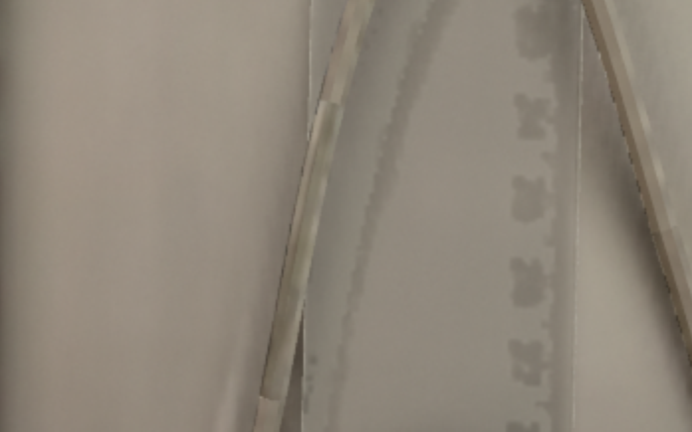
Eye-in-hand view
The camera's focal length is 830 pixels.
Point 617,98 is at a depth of 9.8 cm.
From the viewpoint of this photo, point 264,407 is 9.9 cm away.
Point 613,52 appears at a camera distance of 9.6 cm.
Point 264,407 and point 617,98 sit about 5.6 cm from each other.
